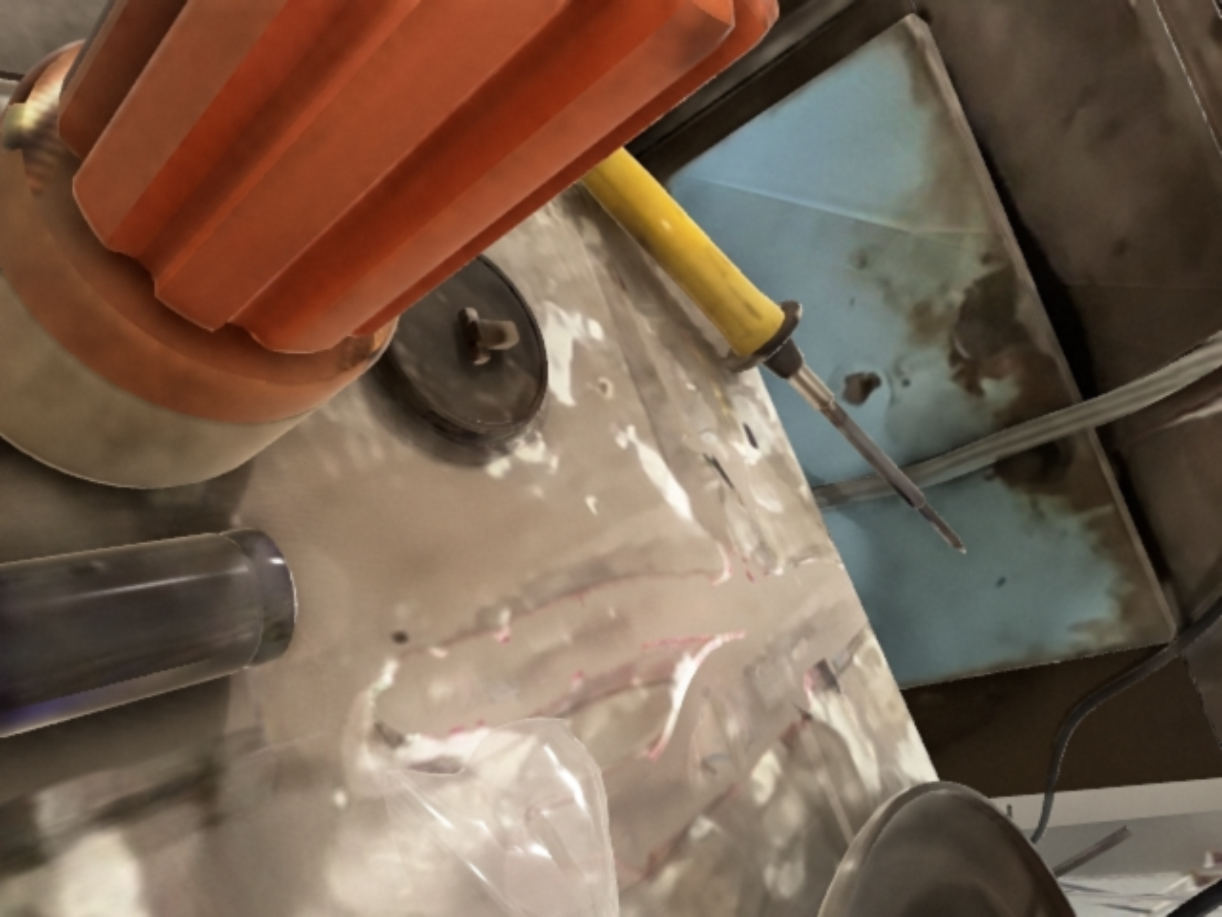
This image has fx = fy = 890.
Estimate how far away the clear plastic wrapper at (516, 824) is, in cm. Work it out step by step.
True size ≈ 4.1 cm
Endpoints: (395, 839), (607, 813)
Size in the image = √((607 - 395)² + (839 - 813)²) = 214 px
Distance = focal length · true size / size in the image = 890 · 4.1 / 214 = 17.1 cm
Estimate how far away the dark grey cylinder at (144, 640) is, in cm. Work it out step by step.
True size ≈ 2.2 cm
Endpoints: (130, 544), (152, 695)
Size in the image = √((152 - 130)² + (695 - 544)²) = 153 px
Distance = focal length · true size / size in the image = 890 · 2.2 / 153 = 12.8 cm
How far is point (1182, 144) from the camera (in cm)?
36.1
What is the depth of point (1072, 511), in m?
0.381
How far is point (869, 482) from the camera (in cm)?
42.5
